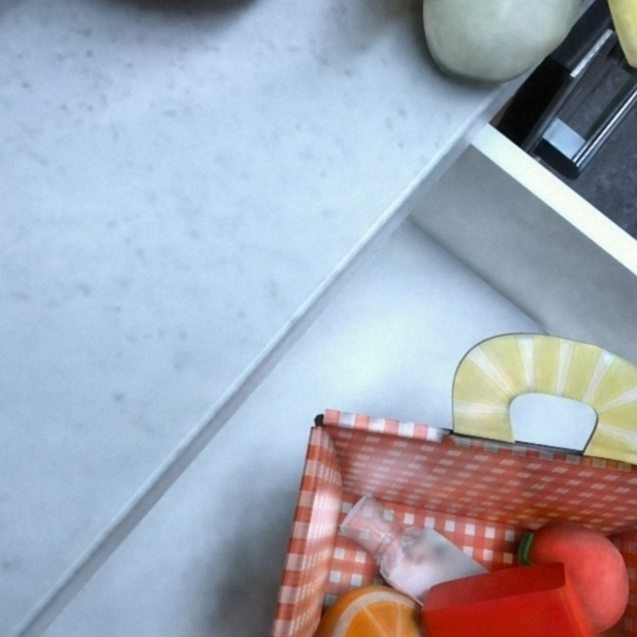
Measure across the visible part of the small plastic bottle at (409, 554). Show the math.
Actual size ≈ 3.2 cm
Edges: (388, 583), (430, 527)
Size in pixels = √((430 - 388)² + (583 - 527)²) = 70 px
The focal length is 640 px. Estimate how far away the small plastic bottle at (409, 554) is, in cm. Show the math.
Distance = focal length · actual size / size in pixels = 640 · 3.2 / 70 = 29.3 cm
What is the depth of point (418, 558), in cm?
29.3
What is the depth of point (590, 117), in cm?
126.2
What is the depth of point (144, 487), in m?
0.159
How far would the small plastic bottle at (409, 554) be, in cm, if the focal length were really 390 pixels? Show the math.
Distance = focal length · actual size / size in pixels = 390 · 3.2 / 70 = 17.8 cm
